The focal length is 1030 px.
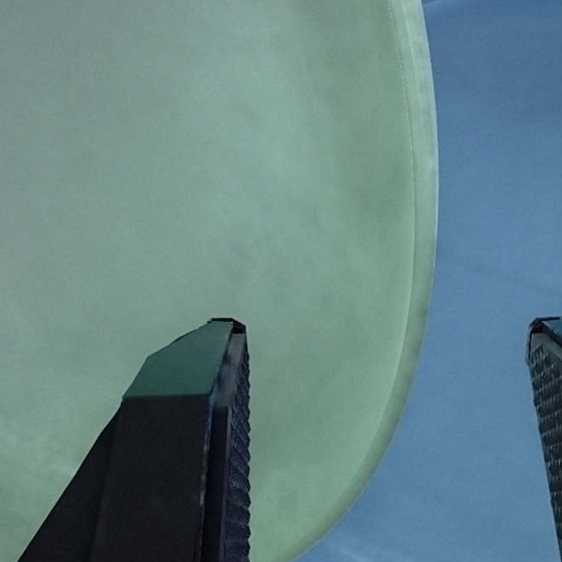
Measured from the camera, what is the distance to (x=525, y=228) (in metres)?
0.180

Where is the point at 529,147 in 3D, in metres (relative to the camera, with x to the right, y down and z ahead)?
(0.041, -0.022, 0.169)

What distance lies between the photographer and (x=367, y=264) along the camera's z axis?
0.452 ft

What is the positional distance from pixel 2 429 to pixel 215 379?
0.470ft

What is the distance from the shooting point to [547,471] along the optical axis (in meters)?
0.097

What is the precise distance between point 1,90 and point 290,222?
5.5 centimetres

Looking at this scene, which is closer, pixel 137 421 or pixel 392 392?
pixel 137 421

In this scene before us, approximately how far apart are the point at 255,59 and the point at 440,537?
5.74 inches

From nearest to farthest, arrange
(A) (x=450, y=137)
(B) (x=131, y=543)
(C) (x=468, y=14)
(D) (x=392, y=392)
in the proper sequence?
(B) (x=131, y=543), (D) (x=392, y=392), (C) (x=468, y=14), (A) (x=450, y=137)

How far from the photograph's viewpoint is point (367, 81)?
0.412 feet

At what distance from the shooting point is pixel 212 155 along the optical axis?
15.0cm

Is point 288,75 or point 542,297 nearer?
point 288,75

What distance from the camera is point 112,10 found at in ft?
0.482

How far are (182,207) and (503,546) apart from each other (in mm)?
130

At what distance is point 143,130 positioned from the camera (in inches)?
6.10

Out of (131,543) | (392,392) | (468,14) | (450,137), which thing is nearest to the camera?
(131,543)

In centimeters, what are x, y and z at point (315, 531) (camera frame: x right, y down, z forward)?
(0.5, 3.5, 14.0)

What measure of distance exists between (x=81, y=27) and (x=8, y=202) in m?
0.041

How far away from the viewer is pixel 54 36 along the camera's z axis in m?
0.155

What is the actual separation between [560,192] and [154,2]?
2.93 inches

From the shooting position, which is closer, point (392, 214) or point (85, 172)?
point (392, 214)

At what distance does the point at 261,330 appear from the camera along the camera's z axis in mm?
160

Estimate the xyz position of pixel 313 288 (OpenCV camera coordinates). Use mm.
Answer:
(5, 1, 149)
